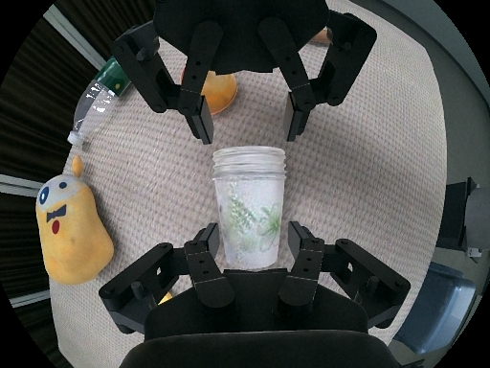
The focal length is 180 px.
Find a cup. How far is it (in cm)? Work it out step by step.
Pixel: (264, 164)
Edge pixels: (212, 166), (286, 164)
Size in pixels = √((286 − 212)² + (166 − 164)²) = 74 px
True size ≈ 6.5 cm
Depth = focal length × true size ÷ size in pixels = 180 × 6.5 ÷ 74 = 15.8 cm
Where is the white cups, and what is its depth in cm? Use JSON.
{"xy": [252, 222], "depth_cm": 14.5}
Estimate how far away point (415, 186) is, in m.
0.201
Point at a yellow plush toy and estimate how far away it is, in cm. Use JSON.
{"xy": [58, 217], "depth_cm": 12.7}
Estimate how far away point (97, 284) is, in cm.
20.2
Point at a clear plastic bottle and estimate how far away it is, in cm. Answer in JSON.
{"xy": [89, 120], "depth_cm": 19.3}
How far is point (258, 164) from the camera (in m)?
0.143
